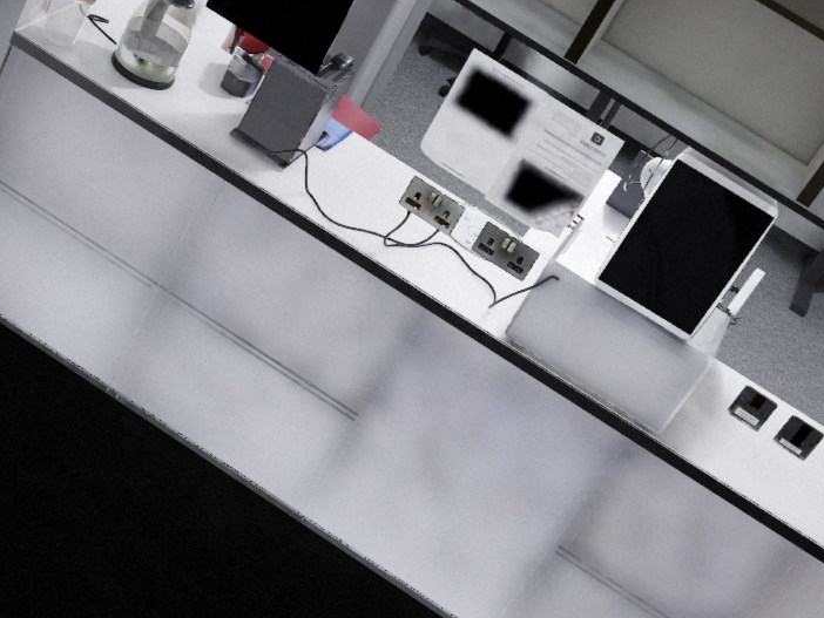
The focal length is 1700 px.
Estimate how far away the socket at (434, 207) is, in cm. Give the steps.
Real size: about 14.5 cm
Endpoints: (406, 189), (457, 222)
Apparent size = sqrt((457 - 406)^2 + (222 - 189)^2) = 61 px
Distance from the camera = focal length * real size / apparent size = 1700 * 14.5 / 61 = 404.1 cm
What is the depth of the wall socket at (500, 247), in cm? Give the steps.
Real size: about 14.6 cm
Endpoints: (478, 234), (531, 267)
Apparent size = sqrt((531 - 478)^2 + (267 - 234)^2) = 62 px
Distance from the camera = focal length * real size / apparent size = 1700 * 14.6 / 62 = 400.3 cm
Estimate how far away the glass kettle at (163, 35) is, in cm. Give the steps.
Real size: about 16.4 cm
Endpoints: (129, 18), (187, 47)
Apparent size = sqrt((187 - 129)^2 + (47 - 18)^2) = 65 px
Distance from the camera = focal length * real size / apparent size = 1700 * 16.4 / 65 = 428.9 cm
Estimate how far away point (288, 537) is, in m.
4.65
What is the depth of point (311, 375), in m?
4.35
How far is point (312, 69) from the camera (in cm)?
400.7
